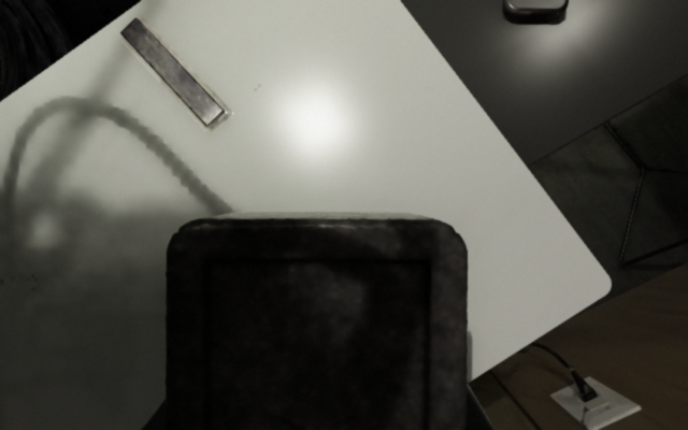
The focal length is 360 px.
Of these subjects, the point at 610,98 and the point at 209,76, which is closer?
the point at 209,76

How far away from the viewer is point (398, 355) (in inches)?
2.39

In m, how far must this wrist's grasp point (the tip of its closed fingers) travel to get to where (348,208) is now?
0.072

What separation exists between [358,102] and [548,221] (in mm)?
83

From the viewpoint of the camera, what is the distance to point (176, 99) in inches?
5.89

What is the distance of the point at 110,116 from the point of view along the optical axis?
0.501ft

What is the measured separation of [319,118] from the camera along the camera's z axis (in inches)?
5.61

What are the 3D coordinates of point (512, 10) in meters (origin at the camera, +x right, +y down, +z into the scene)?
(0.088, -0.108, 0.191)

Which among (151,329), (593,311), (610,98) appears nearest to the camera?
(151,329)

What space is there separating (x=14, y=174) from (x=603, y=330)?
105.6cm

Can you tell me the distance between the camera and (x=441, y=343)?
2.34 inches

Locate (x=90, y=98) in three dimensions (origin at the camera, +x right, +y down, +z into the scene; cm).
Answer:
(-10.8, -5.0, 15.5)

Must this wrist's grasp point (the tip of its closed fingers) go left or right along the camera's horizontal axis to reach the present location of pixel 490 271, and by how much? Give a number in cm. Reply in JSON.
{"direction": "right", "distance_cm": 5.7}

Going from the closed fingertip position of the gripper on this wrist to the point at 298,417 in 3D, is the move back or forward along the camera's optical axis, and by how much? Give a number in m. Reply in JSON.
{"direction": "back", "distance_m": 0.021}

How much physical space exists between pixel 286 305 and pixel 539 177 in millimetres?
1190

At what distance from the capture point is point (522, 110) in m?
0.190

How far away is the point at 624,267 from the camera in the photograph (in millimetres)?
1016

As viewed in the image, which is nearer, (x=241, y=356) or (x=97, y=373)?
(x=241, y=356)

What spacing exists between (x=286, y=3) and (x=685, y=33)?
7.92 inches

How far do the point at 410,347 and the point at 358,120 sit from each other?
3.91 inches

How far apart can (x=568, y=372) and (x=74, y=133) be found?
0.894 meters

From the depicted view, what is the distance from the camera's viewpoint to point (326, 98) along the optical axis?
143 mm

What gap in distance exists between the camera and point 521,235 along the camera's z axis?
5.11 inches

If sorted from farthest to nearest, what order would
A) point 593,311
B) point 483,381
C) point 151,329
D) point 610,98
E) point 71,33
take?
1. point 593,311
2. point 483,381
3. point 71,33
4. point 610,98
5. point 151,329

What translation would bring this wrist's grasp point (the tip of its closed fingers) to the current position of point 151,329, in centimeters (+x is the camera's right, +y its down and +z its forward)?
(-7.1, 0.2, 6.0)

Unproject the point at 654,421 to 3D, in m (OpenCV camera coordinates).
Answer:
(0.425, 0.284, 0.498)

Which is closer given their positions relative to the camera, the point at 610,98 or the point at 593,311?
the point at 610,98
